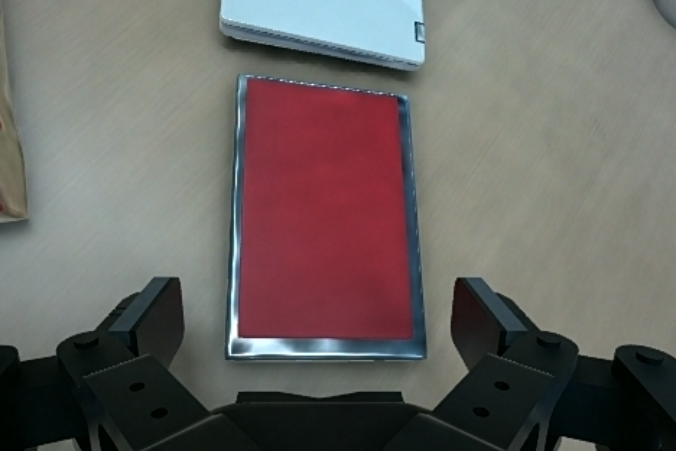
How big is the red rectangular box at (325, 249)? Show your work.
True size ≈ 12.2 cm
Edges: (325, 85), (325, 361)
Size in pixels = 361 − 85 = 276 px
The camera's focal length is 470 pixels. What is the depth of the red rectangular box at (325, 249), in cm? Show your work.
Distance from the camera = focal length × true size ÷ size in pixels = 470 × 12.2 ÷ 276 = 20.8 cm
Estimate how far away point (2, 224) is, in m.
0.18
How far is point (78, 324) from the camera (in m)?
0.18
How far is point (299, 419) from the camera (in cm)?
8.1
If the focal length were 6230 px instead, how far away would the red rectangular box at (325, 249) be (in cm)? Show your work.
Distance from the camera = focal length × true size ÷ size in pixels = 6230 × 12.2 ÷ 276 = 275.4 cm
